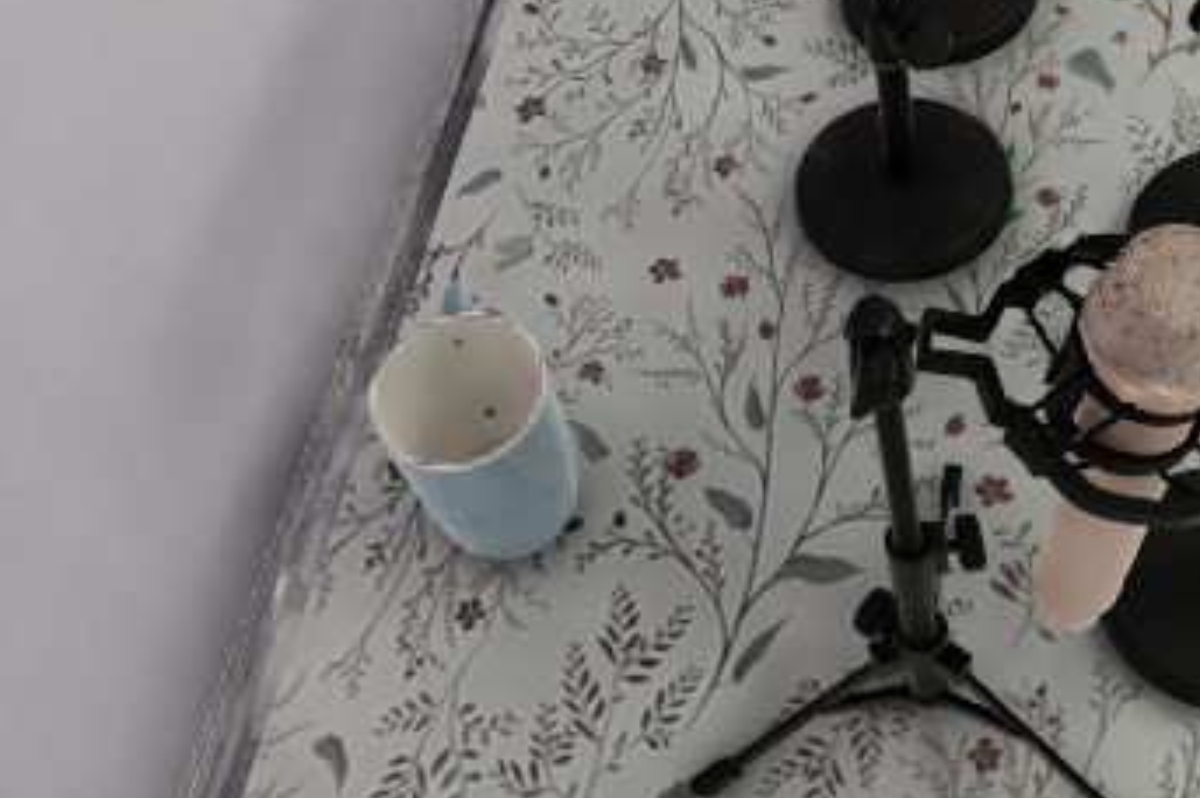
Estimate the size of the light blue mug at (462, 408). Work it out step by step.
Actual size: about 12.1 cm
Endpoints: (397, 343), (570, 516)
Apparent size = sqrt((570 - 397)^2 + (516 - 343)^2) = 245 px
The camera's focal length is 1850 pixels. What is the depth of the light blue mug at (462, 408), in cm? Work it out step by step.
Distance = focal length * actual size / apparent size = 1850 * 12.1 / 245 = 91.4 cm
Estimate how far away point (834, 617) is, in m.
0.854
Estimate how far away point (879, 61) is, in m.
0.887
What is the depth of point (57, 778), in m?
0.777
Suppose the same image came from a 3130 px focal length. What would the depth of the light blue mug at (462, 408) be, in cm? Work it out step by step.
Distance = focal length * actual size / apparent size = 3130 * 12.1 / 245 = 154.6 cm
